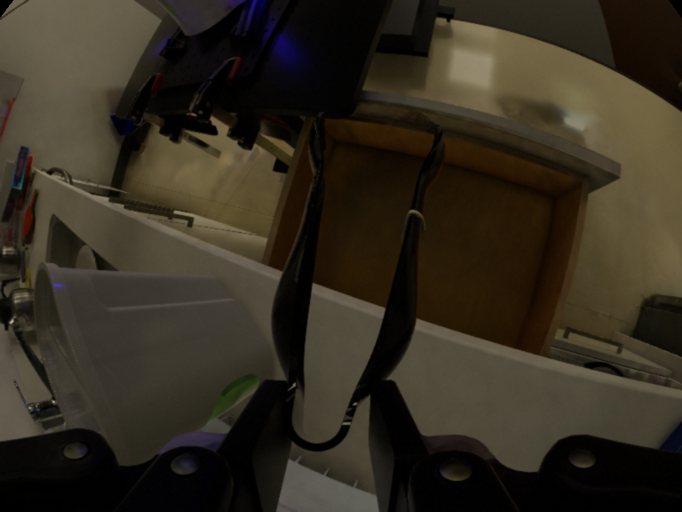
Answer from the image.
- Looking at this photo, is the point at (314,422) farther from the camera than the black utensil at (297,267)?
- yep
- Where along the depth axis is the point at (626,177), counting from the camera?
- approx. 76.5 cm
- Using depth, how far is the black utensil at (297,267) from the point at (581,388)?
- approx. 29.8 cm
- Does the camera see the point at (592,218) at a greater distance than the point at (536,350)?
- yep
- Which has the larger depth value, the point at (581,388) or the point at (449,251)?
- the point at (449,251)
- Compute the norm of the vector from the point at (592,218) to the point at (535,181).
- approx. 90.1 cm
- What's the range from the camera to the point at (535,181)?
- approx. 32.4 cm
